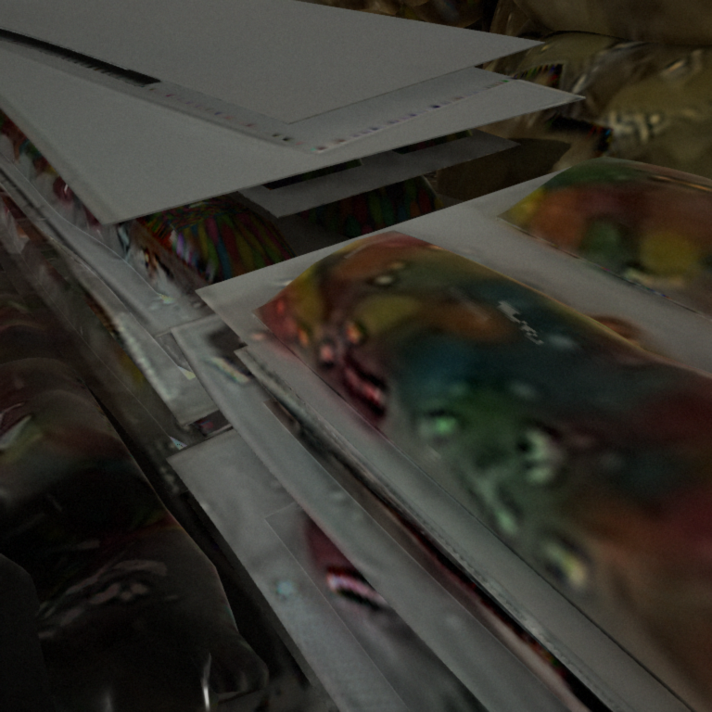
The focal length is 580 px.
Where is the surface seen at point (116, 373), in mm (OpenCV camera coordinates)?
(-108, 8, 260)

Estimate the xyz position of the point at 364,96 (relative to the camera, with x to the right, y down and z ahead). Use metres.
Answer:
(0.003, -0.078, 0.172)

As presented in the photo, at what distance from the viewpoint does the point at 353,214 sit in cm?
23.9

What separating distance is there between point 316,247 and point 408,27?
0.367ft

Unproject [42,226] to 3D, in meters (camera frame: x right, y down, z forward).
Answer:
(-0.142, -0.058, 0.260)

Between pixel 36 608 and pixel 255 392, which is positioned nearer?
pixel 36 608

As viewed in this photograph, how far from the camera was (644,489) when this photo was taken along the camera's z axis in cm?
7.5

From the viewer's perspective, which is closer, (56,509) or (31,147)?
(56,509)

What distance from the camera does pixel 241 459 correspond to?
169 mm

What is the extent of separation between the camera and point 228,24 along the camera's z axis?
257mm

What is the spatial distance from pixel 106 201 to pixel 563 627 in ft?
0.416

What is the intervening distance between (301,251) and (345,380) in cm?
13.2

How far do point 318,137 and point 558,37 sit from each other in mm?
151

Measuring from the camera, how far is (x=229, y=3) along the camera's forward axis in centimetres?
30.2

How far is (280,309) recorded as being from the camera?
0.395 ft

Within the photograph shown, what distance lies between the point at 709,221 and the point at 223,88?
14.1cm

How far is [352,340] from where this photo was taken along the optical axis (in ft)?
0.345

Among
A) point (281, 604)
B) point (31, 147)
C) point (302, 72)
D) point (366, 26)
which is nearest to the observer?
point (281, 604)

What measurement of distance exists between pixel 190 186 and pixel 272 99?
0.046 metres

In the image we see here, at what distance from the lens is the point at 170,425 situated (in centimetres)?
23.3

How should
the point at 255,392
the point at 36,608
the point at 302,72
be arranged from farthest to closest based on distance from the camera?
the point at 302,72 → the point at 255,392 → the point at 36,608

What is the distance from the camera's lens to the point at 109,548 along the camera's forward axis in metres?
0.193

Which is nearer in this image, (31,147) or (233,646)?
(233,646)
